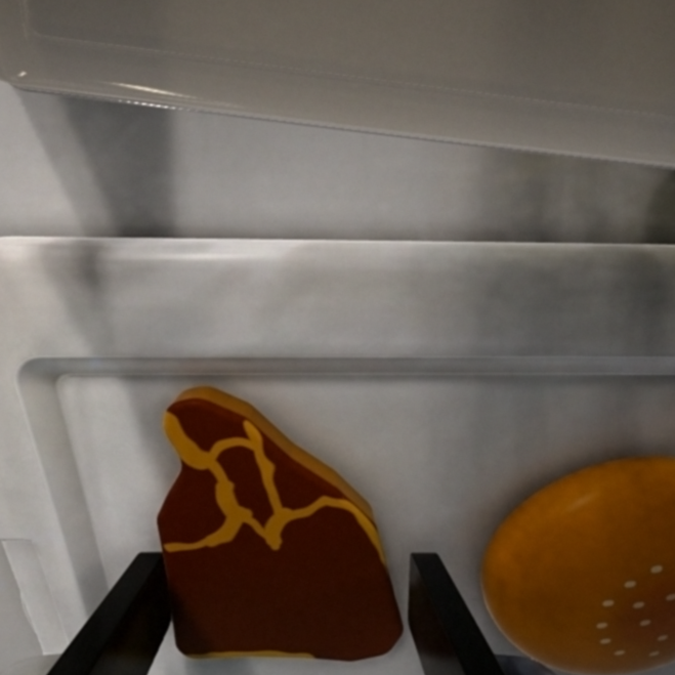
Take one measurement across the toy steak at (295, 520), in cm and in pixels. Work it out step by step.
Real size ≈ 5.1 cm
Edges: (160, 541), (372, 509)
Size in pixels = √((372 − 160)² + (541 − 509)²) = 214 px
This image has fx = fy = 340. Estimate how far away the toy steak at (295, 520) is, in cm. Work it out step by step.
Depth = focal length × real size / size in pixels = 340 × 5.1 / 214 = 8.1 cm
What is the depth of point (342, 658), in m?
0.096
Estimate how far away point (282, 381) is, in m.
0.077
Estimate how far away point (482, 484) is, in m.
0.088
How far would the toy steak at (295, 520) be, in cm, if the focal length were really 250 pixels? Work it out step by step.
Depth = focal length × real size / size in pixels = 250 × 5.1 / 214 = 6.0 cm
